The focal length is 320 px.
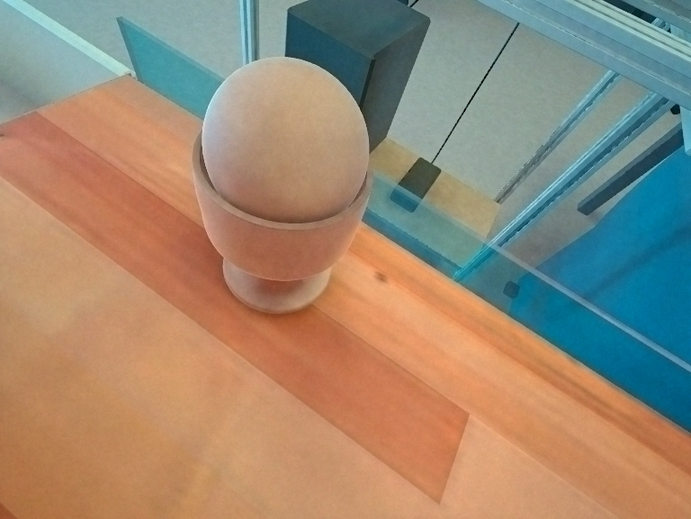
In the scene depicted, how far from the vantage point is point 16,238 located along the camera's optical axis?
11.2 cm

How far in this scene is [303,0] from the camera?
1.464 meters

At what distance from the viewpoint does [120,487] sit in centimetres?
8.4

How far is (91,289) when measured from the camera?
4.26 inches

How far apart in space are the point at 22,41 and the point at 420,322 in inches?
11.60

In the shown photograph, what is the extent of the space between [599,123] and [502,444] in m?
1.898

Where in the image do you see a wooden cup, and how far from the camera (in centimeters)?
(295, 267), 8.4 centimeters

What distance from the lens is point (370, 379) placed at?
0.113m

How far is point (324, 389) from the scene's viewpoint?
0.354 feet

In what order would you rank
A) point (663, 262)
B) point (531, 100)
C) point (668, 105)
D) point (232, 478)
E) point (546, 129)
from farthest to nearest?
point (531, 100) → point (546, 129) → point (663, 262) → point (668, 105) → point (232, 478)

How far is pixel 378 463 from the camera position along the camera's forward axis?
0.100 m

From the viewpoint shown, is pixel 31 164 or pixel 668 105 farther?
pixel 668 105

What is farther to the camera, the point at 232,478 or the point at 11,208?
the point at 11,208

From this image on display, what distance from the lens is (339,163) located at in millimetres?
68

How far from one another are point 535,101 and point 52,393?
5.990 feet

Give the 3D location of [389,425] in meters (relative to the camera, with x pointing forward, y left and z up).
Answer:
(0.107, -0.015, -0.056)

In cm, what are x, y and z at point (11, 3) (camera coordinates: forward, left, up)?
(17.9, 18.8, 14.4)

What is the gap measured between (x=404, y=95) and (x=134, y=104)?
126.0 cm
